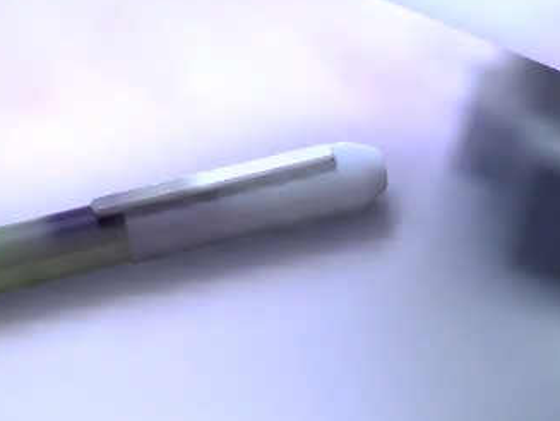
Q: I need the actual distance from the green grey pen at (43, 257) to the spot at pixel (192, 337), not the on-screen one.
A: Roughly 2.3 centimeters.
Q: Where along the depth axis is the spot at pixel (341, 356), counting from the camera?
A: Roughly 21.4 centimeters.
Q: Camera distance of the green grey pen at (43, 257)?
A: Roughly 21.6 centimeters.
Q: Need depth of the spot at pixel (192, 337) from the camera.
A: Roughly 21.6 centimeters.
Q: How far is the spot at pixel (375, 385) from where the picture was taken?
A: Roughly 21.1 centimeters.
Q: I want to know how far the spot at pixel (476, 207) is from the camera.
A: Roughly 23.0 centimeters.
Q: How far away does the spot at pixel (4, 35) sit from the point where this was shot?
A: Roughly 25.6 centimeters.
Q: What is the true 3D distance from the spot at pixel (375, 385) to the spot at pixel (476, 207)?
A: Roughly 3.4 centimeters.
